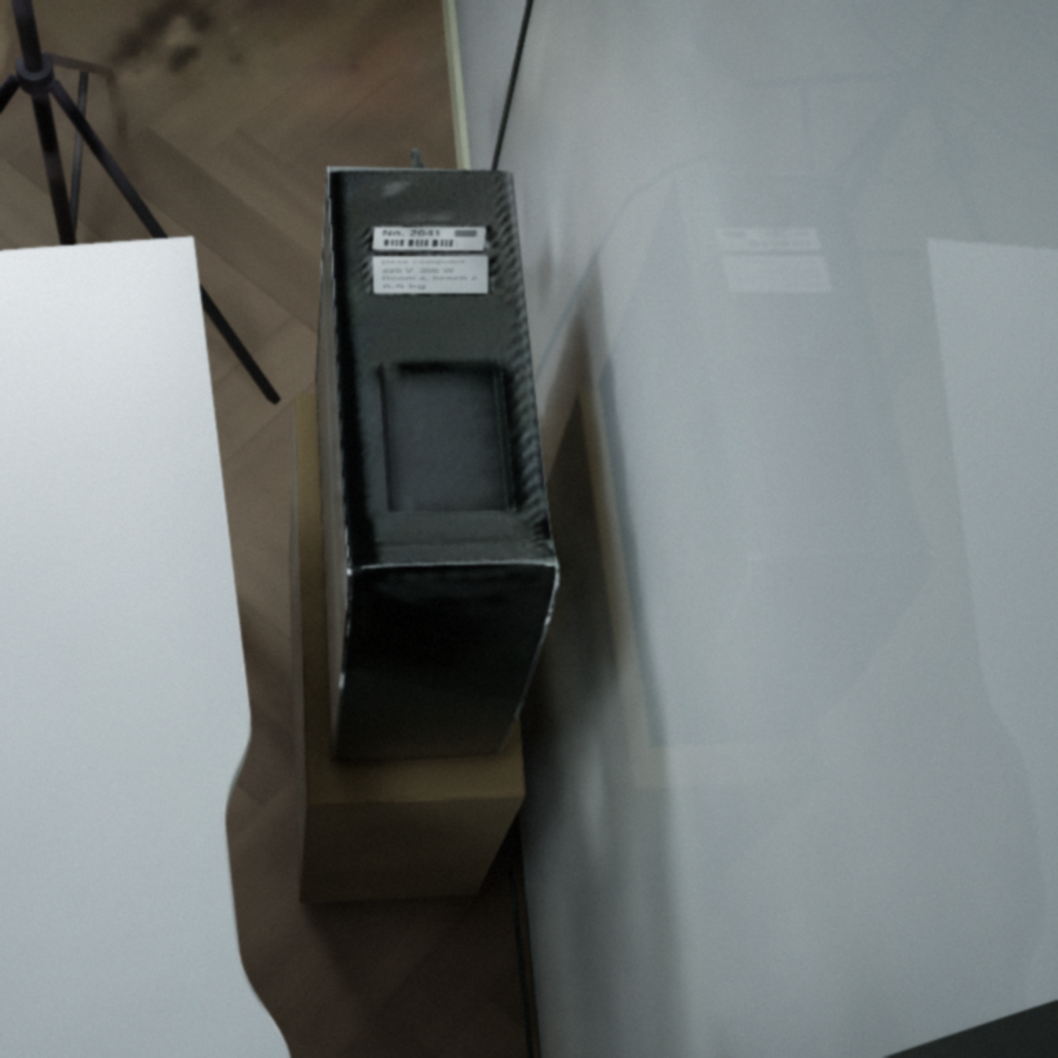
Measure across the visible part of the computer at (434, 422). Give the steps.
True size ≈ 55.0 cm
Edges: (424, 168), (448, 757)
Size in pixels = √((448 - 424)² + (757 - 168)²) = 589 px
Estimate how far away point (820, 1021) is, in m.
1.01
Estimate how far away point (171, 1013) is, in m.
1.30
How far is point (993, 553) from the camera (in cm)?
76.3
